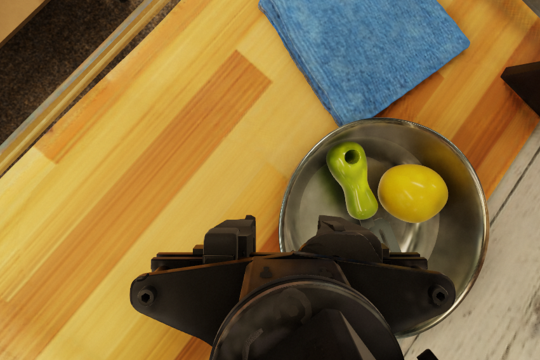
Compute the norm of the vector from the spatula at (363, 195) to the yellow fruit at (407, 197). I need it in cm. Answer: Straight line: 2.4 centimeters.
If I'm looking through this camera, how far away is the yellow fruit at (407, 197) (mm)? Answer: About 217 millimeters.
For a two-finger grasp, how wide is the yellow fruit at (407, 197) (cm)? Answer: Around 3.8 centimeters, I'd say.
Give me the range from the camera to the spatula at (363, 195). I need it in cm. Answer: About 22.0 centimeters.
